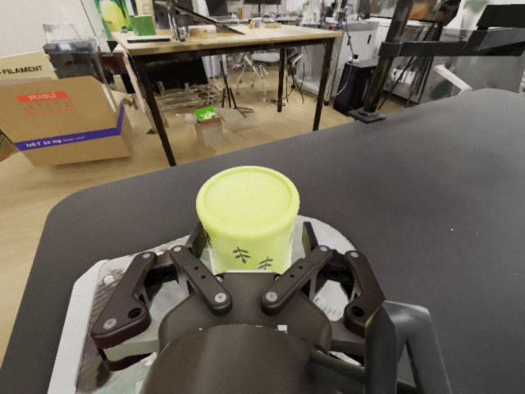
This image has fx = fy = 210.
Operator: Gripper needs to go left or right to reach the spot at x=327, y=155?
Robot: Confirmed: right.
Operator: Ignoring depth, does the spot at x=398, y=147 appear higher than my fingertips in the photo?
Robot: Yes.
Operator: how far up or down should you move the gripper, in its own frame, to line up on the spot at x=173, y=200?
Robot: Go 3.4 cm down.
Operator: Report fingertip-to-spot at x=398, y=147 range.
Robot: 41.2 cm in a straight line.
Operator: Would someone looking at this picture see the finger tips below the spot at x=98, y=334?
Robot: No.
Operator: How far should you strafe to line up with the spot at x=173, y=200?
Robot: Should be 13.1 cm to the left.
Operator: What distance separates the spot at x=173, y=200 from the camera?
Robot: That's 33.3 cm.
